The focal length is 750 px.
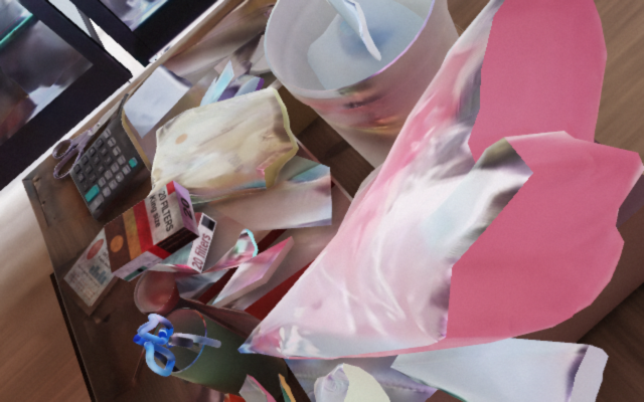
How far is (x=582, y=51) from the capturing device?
1.555ft

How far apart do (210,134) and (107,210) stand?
1.041 ft

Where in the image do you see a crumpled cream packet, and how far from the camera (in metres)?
(201, 137), 0.767 metres

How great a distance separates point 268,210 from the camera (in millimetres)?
704

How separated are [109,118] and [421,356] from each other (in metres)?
0.754

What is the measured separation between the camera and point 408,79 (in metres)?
0.627

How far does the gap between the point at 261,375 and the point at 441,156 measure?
36.9 cm

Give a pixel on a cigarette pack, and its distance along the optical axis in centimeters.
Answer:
(141, 223), 71.0 centimeters

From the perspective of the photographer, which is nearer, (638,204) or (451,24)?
(638,204)

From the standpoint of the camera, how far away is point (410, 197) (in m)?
0.464

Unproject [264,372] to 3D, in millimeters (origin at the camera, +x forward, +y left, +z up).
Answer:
(739, 57, -170)

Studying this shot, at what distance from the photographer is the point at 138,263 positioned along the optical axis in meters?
0.702

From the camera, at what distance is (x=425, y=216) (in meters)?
0.438

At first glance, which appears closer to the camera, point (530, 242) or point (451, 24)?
point (530, 242)

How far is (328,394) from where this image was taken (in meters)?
0.547

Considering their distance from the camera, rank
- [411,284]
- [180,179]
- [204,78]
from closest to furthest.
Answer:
[411,284] < [180,179] < [204,78]

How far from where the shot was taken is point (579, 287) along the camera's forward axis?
0.384 metres

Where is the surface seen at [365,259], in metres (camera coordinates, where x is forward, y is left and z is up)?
(0.491, -0.029, -0.039)

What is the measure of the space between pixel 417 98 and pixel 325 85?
0.102 m
